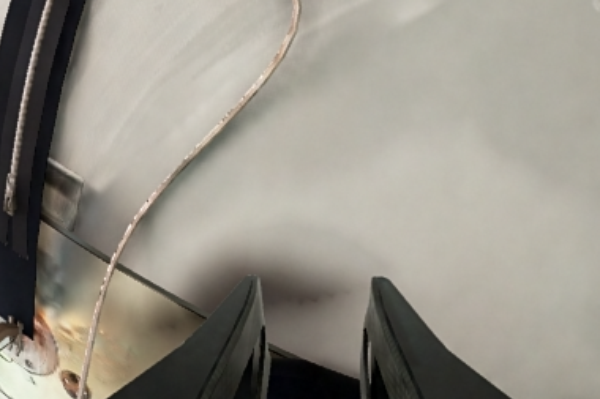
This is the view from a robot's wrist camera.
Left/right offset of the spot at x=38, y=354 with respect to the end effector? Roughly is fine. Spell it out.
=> eighteen centimetres left
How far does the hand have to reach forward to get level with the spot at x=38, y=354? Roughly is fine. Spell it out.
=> seven centimetres
